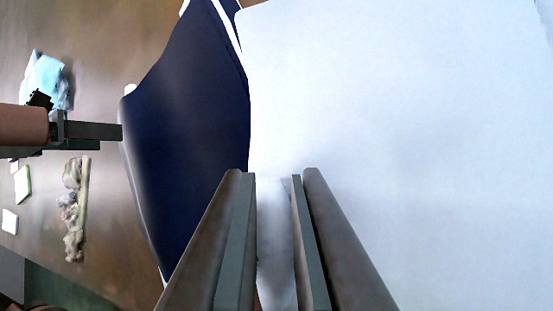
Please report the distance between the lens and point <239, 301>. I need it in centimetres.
Somewhere near 3.8 centimetres.
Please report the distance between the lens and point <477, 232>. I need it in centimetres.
Somewhere near 10.9 centimetres.
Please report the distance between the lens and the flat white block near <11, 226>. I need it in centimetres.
Somewhere near 145.5 centimetres.
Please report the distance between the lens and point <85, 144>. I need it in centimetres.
Somewhere near 48.0 centimetres.
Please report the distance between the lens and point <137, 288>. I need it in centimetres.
Somewhere near 61.7 centimetres.
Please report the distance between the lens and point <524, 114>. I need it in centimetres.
Somewhere near 11.5 centimetres.
